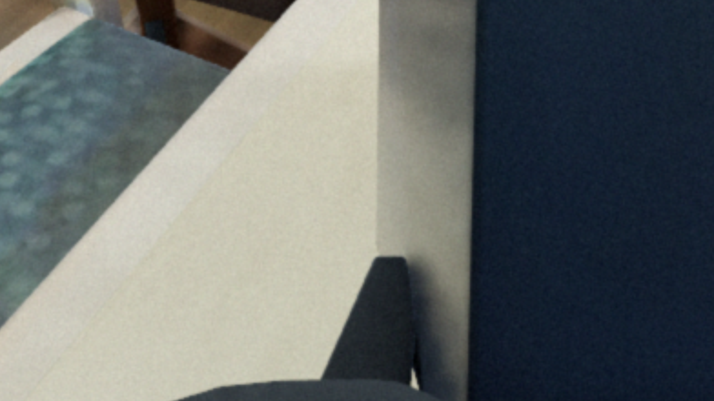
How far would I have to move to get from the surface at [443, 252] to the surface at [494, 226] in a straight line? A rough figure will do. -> Estimated: 2 centimetres.
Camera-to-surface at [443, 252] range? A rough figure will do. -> Its depth is about 11 centimetres.
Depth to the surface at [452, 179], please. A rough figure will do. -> Around 10 centimetres.
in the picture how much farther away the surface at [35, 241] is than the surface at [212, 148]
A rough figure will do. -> 37 centimetres.
